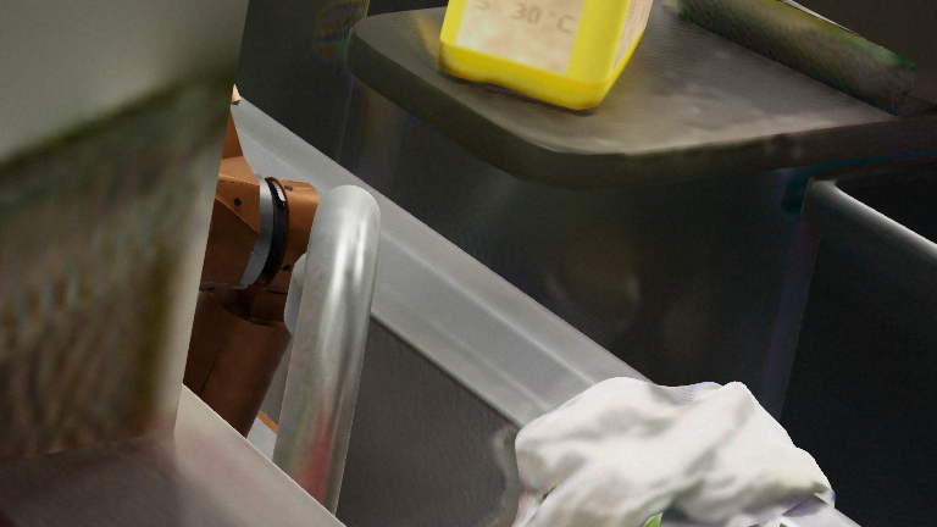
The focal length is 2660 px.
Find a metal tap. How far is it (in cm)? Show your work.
Location: (341, 227)
Edges: (292, 343), (363, 354)
Apparent span = sqrt((363 - 292)^2 + (354 - 343)^2) = 72 px
Real span ≈ 1.8 cm
Depth = focal length * real span / apparent span = 2660 * 1.8 / 72 = 66.5 cm
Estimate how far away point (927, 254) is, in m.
1.919
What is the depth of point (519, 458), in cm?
121.6
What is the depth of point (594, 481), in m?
1.183
